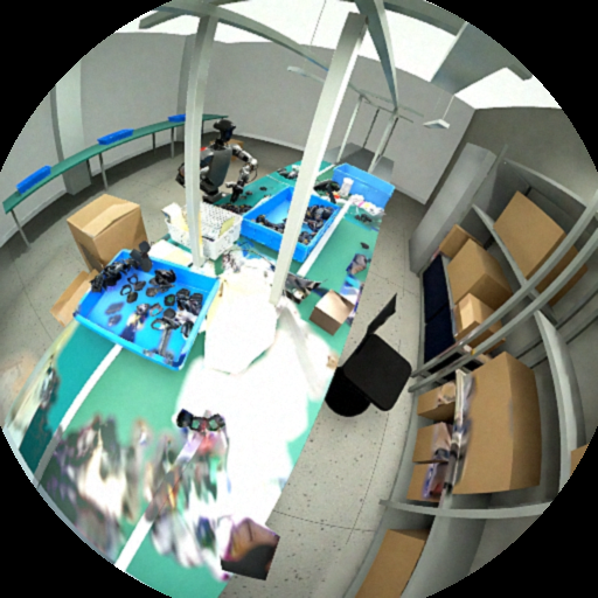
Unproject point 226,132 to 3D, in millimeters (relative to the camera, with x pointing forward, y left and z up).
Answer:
(1035, 438, 1000)

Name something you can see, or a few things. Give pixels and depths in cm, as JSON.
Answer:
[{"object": "dark pouch", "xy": [292, 285], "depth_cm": 92.3}, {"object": "blue bin", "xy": [117, 328], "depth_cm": 67.5}, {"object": "small carton", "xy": [334, 314], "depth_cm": 85.0}, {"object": "white paper", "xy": [237, 318], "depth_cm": 84.2}]

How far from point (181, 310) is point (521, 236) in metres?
2.013

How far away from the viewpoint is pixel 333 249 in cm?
128.4

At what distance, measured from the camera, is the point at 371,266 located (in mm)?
2508

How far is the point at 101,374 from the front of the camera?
0.559 metres

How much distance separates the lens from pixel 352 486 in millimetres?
1088

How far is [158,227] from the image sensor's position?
2119mm

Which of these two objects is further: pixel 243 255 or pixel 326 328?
pixel 243 255

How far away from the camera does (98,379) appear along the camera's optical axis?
1.795ft

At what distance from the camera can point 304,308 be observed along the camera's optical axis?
96.8cm

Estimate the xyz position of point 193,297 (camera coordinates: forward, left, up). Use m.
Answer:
(0.840, 0.429, 0.007)

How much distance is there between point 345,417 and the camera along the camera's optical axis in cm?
140.0

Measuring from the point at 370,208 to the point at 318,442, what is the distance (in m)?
1.887

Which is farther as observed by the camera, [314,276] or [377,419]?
[377,419]

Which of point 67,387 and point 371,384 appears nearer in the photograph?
point 67,387

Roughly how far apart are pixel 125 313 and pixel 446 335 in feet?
6.922

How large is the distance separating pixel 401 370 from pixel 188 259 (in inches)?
51.67
